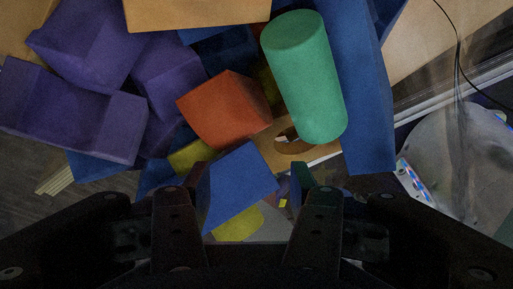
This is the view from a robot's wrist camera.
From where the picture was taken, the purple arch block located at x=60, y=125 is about 23 cm away.
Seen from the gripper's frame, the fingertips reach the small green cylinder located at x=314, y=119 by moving 4 cm right, 2 cm up and 6 cm forward.
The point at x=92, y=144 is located 10 cm from the end effector's fingertips.
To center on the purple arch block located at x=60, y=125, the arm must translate left.
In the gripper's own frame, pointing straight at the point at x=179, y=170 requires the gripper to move down.
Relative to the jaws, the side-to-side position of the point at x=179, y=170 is 5 cm left.
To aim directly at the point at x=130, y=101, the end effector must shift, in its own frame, up.
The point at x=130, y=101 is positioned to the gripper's left.
